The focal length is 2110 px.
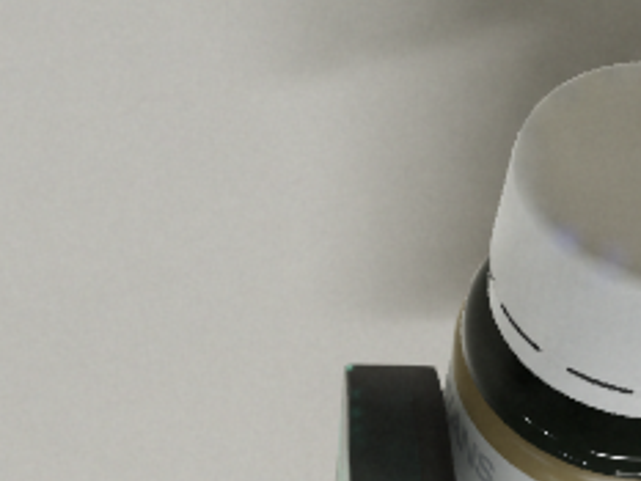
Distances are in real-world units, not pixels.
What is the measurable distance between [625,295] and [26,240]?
0.279ft

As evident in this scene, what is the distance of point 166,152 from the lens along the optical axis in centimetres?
19.9

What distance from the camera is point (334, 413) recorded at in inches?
9.12

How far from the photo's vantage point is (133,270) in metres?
0.21

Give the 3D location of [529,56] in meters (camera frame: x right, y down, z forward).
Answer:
(0.019, -0.017, 0.196)

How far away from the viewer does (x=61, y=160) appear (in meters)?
0.20

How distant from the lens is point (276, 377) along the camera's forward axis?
0.741 ft

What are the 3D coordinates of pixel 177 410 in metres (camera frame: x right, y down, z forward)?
(-0.015, 0.018, 0.228)

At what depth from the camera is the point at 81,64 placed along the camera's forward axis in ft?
0.62

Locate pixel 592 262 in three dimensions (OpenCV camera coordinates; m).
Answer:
(0.017, 0.001, 0.135)

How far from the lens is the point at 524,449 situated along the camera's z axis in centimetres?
14.9

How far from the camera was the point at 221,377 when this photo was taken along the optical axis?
0.737ft

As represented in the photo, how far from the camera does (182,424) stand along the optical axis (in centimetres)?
23.0

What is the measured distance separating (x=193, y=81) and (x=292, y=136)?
0.040 ft

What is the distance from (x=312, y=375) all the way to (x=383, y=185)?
1.14 inches
